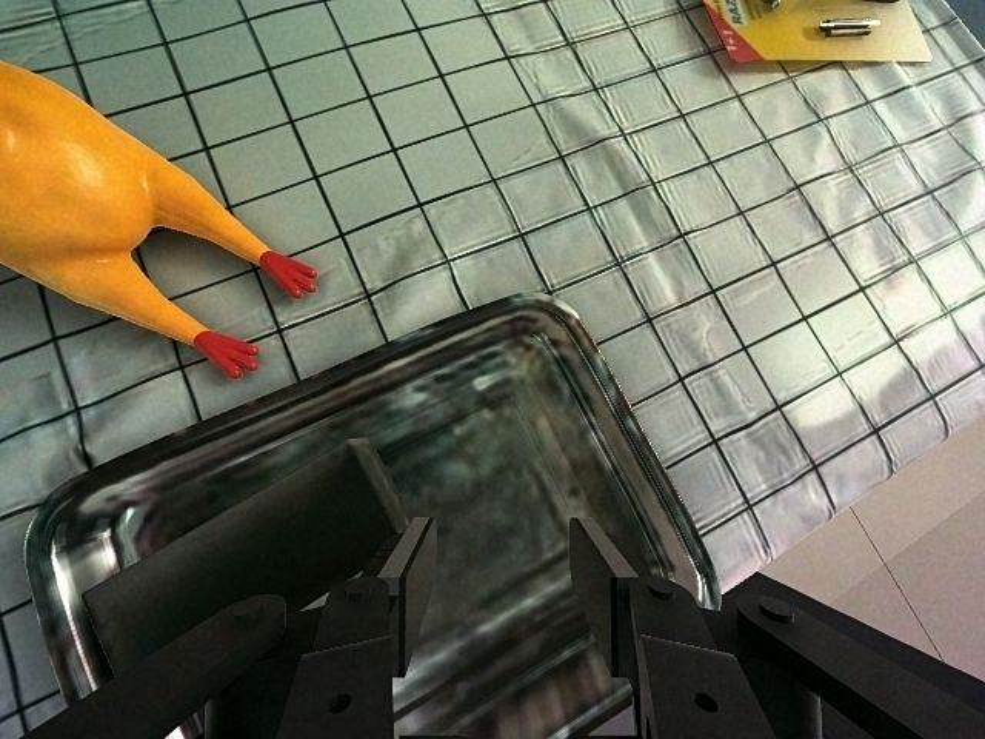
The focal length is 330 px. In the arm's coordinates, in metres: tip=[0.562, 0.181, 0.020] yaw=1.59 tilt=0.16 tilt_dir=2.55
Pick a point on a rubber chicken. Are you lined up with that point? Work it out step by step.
Rubber chicken: pixel (50, 236)
Where the gripper would land: (489, 509)
Offset right in the image ≈ -0.180 m
Offset up in the image ≈ 0.115 m
Image right, in the arm's axes = (cos(yaw), sin(yaw)) = (cos(1.59), sin(1.59)) = (-0.019, 1.000)
Image up, in the arm's axes = (-sin(yaw), cos(yaw)) = (-1.000, -0.019)
Move = offset right × image right + offset up × image up = -0.180 × (-0.019, 1.000) + 0.115 × (-1.000, -0.019) = (-0.112, -0.182) m
New position = tip + move = (0.562, 0.181) + (-0.112, -0.182) = (0.450, -0.001) m
Distance to move = √((-0.112)² + (-0.182)²) = 0.214 m
Lined up (within 0.02 m)? 0.214 ≥ 0.02, so no
